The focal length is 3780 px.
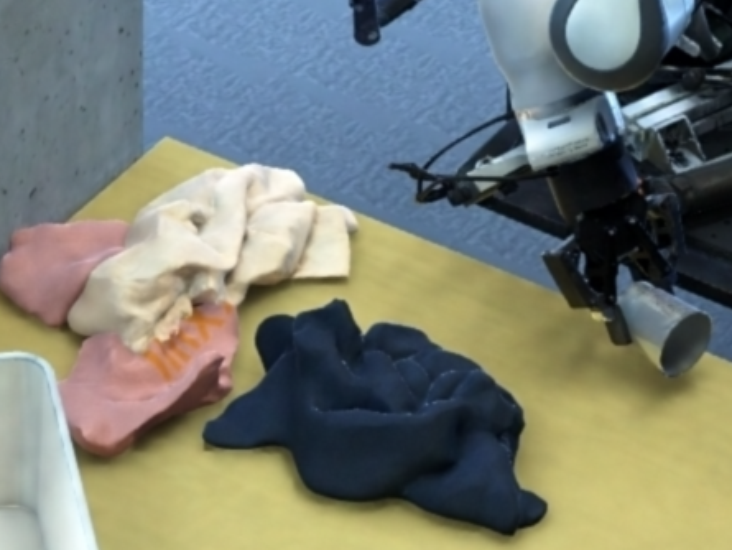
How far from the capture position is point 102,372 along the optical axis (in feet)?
10.77

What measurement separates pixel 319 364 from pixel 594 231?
27.3 cm

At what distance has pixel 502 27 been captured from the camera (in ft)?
10.60

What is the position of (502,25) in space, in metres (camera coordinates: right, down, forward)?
(0.117, -0.213, 3.232)

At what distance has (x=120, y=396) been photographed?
3.26 m

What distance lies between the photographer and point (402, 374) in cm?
321.7

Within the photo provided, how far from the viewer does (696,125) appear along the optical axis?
3.60 m

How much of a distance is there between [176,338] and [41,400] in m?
0.26

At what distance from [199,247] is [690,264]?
46.5cm

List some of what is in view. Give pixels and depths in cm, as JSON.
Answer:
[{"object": "metal cup", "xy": [665, 315], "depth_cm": 326.7}, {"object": "cream cloth", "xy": [211, 219], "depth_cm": 342.2}]

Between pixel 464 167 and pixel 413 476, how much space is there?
1.603 ft

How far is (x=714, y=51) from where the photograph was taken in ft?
11.70

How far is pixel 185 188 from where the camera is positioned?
3.46 meters

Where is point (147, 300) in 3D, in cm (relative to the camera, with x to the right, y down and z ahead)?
(-19.0, 2.2, 330.7)

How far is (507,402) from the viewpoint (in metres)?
3.19
